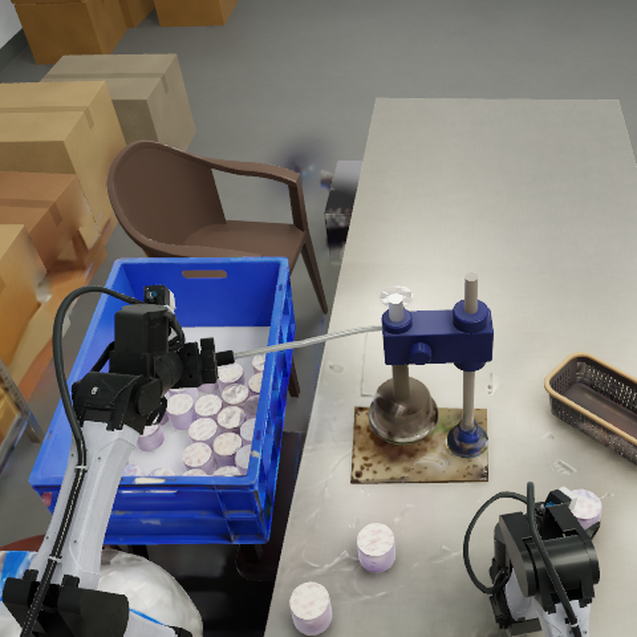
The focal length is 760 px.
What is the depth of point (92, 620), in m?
0.810
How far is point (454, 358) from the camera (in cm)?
127.1
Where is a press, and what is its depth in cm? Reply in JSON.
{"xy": [449, 450], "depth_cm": 146.1}
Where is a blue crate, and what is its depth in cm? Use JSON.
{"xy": [143, 512], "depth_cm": 147.9}
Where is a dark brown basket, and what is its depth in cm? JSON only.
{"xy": [603, 410], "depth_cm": 152.0}
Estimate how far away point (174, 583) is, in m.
1.629
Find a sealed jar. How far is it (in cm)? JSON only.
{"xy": [381, 540], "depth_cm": 127.0}
